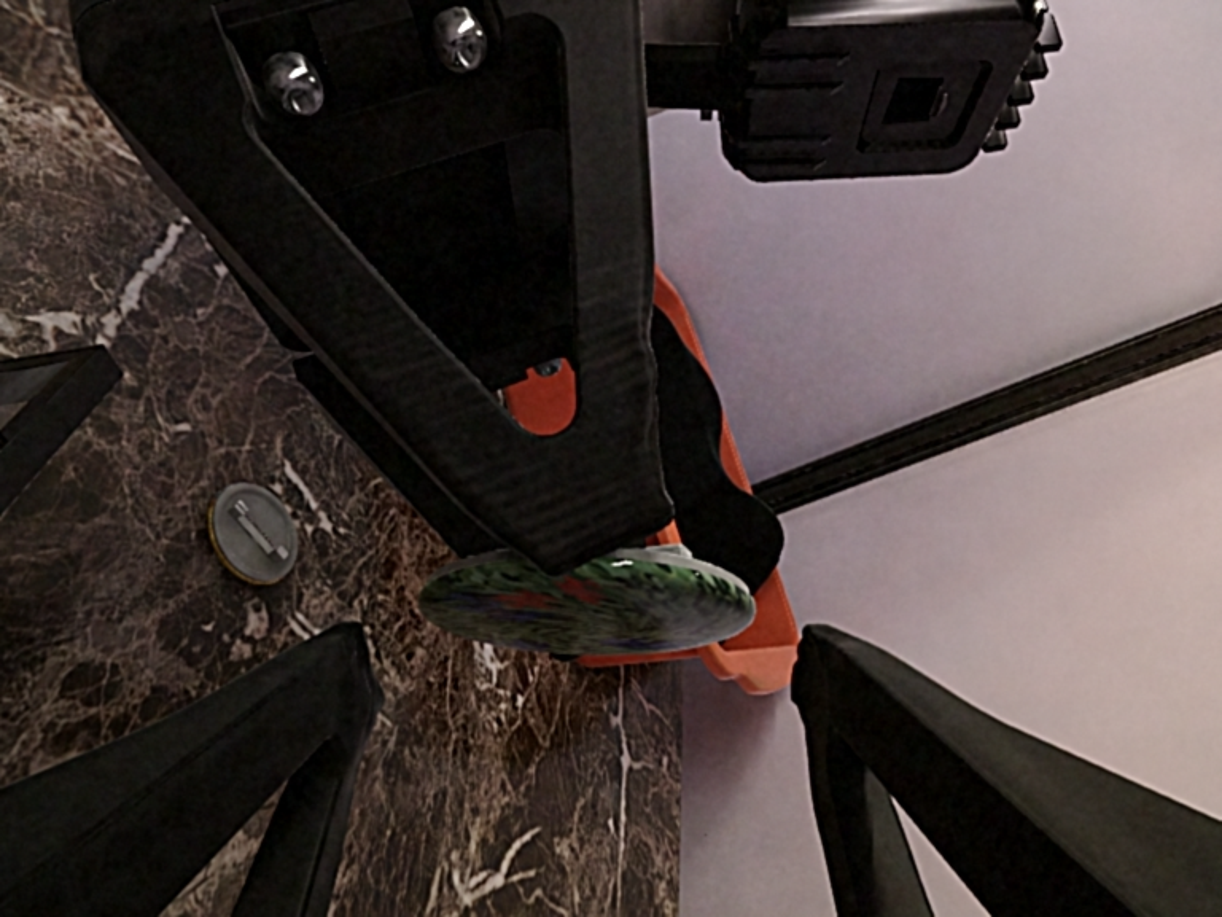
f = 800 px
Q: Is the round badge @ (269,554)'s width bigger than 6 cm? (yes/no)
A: No.
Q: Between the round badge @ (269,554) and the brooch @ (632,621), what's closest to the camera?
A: brooch
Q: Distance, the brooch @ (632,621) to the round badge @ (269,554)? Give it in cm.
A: 27.4
